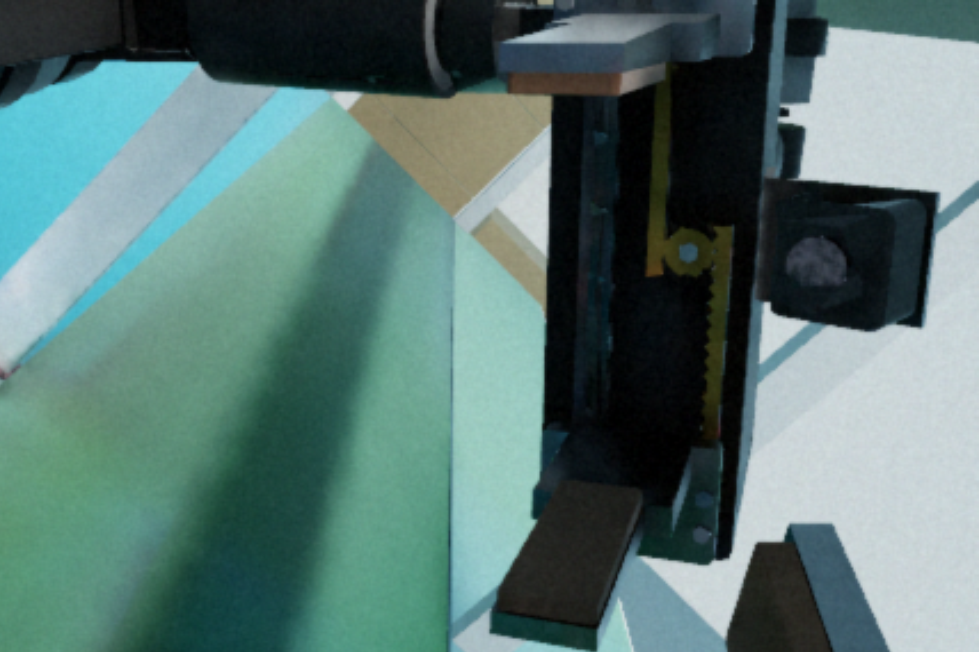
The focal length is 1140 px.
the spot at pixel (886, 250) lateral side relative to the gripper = right
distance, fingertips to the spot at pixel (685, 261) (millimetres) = 152
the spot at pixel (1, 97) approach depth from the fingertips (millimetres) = 385
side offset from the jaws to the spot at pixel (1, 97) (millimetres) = left by 167
